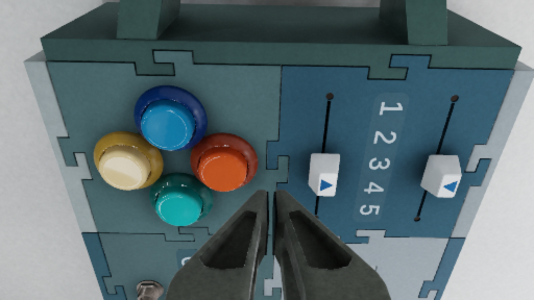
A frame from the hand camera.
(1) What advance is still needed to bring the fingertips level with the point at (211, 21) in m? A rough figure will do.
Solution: 0.07 meters
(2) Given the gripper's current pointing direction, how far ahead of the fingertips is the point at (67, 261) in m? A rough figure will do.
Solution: 0.11 meters
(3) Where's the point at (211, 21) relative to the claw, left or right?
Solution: Left
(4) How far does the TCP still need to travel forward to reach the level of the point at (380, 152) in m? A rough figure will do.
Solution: 0.03 meters
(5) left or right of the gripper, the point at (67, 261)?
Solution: Left
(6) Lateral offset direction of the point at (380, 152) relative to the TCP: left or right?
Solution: Right
